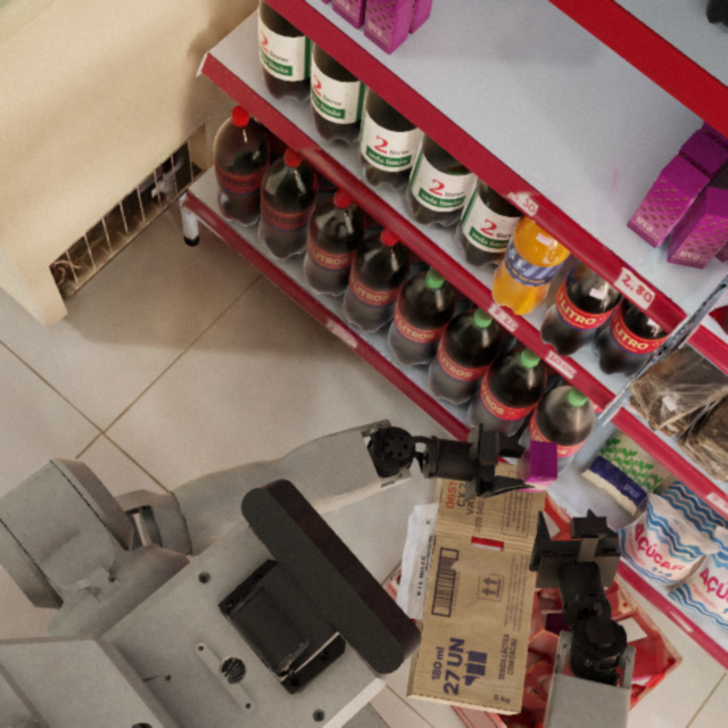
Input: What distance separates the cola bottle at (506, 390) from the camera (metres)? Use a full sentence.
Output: The distance from the camera to the cola bottle at (506, 390) comes out to 1.84 m.
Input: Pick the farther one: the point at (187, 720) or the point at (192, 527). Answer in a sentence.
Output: Of the pair the point at (187, 720) and the point at (192, 527), the one farther out is the point at (192, 527).
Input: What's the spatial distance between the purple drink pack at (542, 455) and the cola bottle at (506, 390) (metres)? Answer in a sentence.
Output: The estimated distance from the cola bottle at (506, 390) to the purple drink pack at (542, 455) is 0.27 m.
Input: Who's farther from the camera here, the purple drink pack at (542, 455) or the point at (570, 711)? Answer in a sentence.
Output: Of the purple drink pack at (542, 455) and the point at (570, 711), the more remote from the camera is the purple drink pack at (542, 455).
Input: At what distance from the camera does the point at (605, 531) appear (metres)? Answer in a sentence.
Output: By my estimate, the point at (605, 531) is 1.42 m from the camera.
